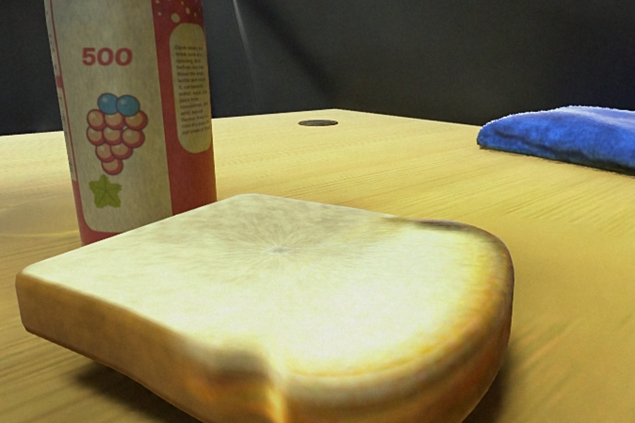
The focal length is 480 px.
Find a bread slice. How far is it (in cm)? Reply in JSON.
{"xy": [405, 345], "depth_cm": 9.3}
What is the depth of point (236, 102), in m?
1.021
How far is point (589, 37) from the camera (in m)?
0.545
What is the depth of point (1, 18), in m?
0.764
